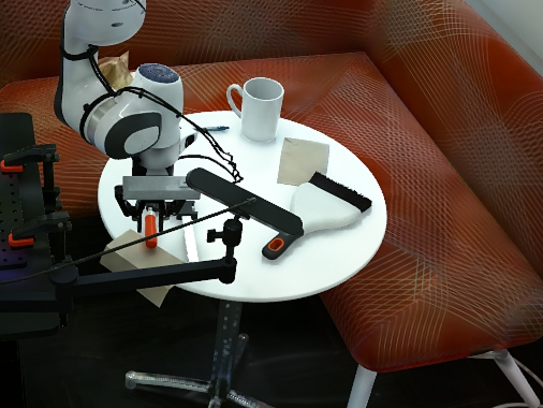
(1) Find the depth of the spot at (317, 55). (Unit: m) Number only.
Solution: 3.05
(2) How much extra distance from the camera does the spot at (471, 148) have compared with the white mug located at (257, 96), in m? Number only.
Solution: 0.44
(3) Can you tell if the spot at (262, 31) is closer to the camera than the brush located at (327, 210)? Write 1 for yes and 0 for no.
Solution: 0
(4) Need to know the nearer one: the spot at (278, 273) or the spot at (203, 16).
Solution: spot at (278, 273)
